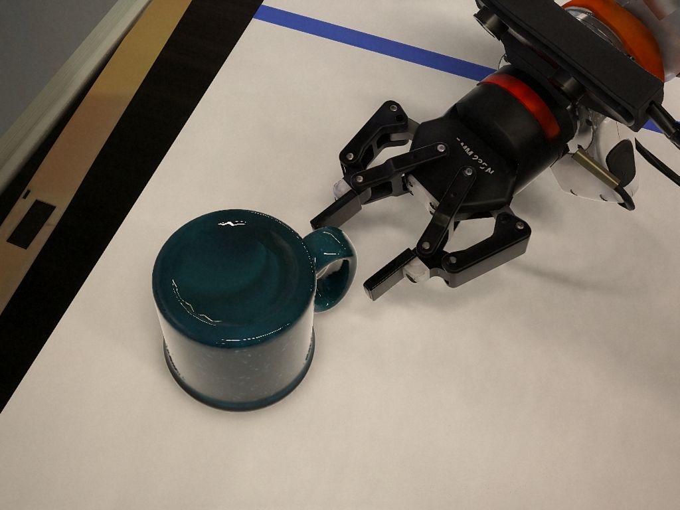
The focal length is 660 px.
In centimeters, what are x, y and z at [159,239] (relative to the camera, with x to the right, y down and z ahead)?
(-13.7, -1.2, 50.2)

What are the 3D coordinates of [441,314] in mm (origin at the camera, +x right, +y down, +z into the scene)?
(75, 44, 488)

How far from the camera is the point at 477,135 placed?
0.440m

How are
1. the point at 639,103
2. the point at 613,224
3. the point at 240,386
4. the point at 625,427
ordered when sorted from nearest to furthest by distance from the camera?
the point at 639,103
the point at 240,386
the point at 625,427
the point at 613,224

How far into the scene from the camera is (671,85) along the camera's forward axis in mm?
657

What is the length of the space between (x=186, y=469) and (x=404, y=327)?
6.94 inches

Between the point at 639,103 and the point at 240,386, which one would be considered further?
the point at 240,386

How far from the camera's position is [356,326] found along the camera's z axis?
18.75 inches

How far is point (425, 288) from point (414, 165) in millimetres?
107

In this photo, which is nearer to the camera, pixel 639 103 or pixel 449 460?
pixel 639 103

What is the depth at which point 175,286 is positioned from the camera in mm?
377

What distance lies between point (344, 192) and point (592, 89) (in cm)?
16.5

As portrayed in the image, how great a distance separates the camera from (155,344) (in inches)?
17.88

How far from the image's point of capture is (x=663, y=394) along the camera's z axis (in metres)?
0.469

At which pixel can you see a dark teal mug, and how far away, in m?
(258, 354), 0.373 m

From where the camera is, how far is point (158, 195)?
1.722 feet

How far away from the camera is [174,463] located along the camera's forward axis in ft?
1.350

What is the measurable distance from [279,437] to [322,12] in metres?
0.437
